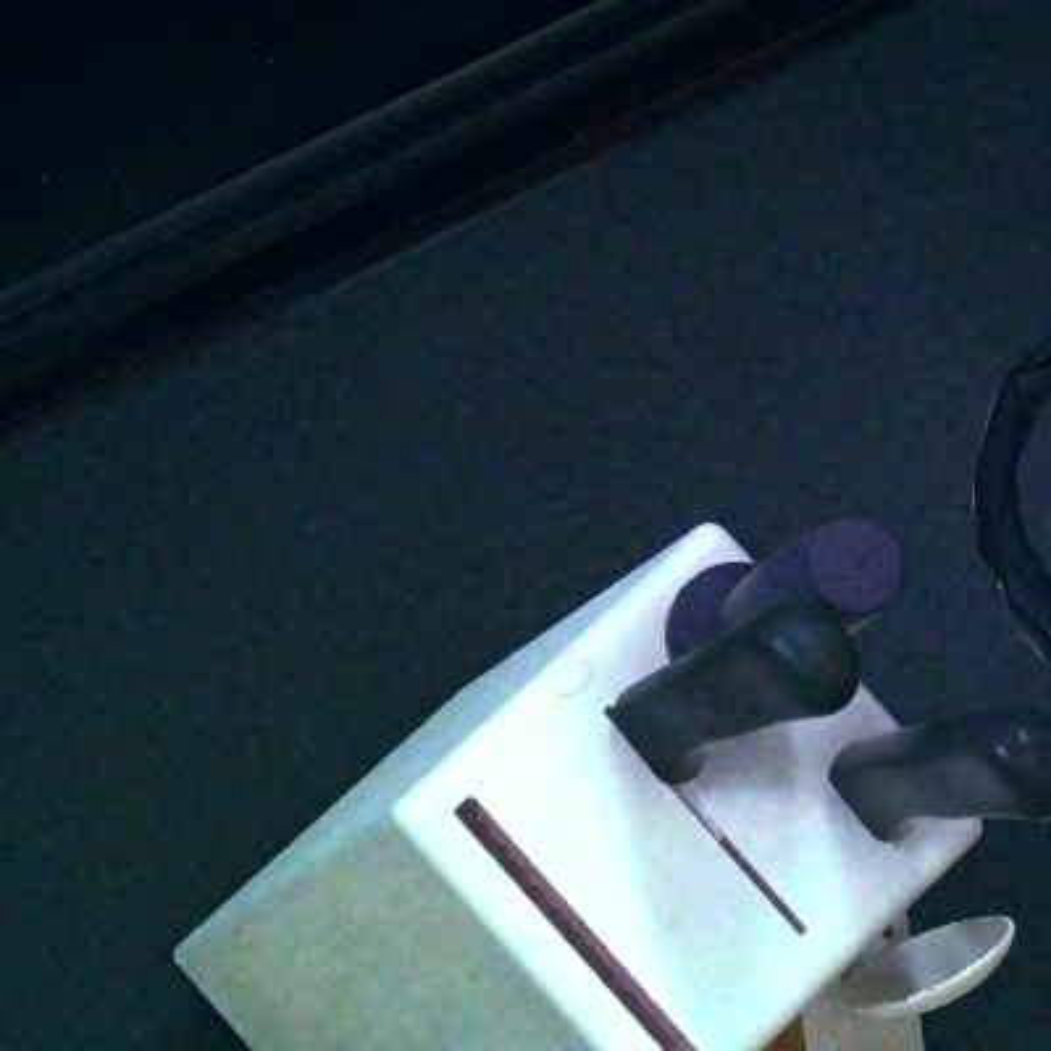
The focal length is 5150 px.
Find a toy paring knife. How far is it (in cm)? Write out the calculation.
Pixel: (944, 771)
Edge pixels: (945, 719), (960, 819)
Apparent size = √((960 - 945)² + (819 - 719)²) = 101 px
Physical size ≈ 1.5 cm
Depth = focal length × physical size / apparent size = 5150 × 1.5 / 101 = 76.5 cm
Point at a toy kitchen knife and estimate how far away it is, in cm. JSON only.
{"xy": [684, 713], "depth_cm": 75.8}
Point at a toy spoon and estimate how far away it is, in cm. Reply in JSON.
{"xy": [936, 970], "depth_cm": 82.8}
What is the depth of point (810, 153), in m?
1.017
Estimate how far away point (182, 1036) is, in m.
0.901
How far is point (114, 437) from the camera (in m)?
0.985
